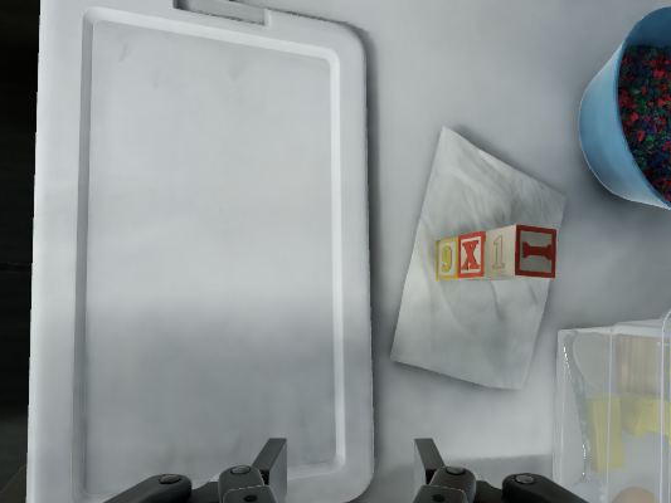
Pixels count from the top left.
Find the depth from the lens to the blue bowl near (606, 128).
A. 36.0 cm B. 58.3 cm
A. 36.0 cm

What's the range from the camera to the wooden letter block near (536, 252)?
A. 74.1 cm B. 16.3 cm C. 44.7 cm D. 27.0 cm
D. 27.0 cm

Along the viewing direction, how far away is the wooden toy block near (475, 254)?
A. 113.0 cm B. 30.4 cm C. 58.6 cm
B. 30.4 cm

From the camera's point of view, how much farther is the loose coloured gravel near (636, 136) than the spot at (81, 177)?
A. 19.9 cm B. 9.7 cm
B. 9.7 cm

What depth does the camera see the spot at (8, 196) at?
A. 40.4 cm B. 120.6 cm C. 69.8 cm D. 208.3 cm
B. 120.6 cm

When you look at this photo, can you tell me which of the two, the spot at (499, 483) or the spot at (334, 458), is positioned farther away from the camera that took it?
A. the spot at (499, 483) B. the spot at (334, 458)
A. the spot at (499, 483)

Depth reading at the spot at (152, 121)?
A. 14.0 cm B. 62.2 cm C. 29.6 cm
C. 29.6 cm

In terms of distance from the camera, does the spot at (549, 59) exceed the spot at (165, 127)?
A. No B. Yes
B. Yes

